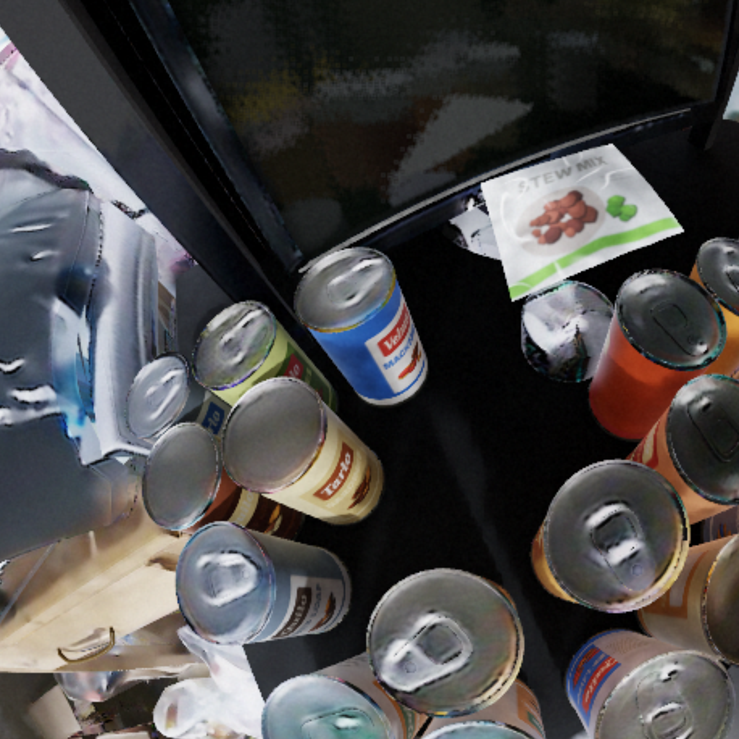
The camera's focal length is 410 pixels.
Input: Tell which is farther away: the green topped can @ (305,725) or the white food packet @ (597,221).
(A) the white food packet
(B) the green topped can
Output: A
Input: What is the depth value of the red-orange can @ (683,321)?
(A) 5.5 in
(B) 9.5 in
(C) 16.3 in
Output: A
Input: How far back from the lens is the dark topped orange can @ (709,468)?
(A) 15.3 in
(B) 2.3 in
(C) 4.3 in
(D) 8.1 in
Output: C
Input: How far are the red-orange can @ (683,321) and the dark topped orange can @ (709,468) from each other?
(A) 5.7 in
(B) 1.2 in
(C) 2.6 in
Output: C
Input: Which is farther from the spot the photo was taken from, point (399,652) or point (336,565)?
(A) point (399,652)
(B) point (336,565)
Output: B
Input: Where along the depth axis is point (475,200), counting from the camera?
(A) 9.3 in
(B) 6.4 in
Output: A
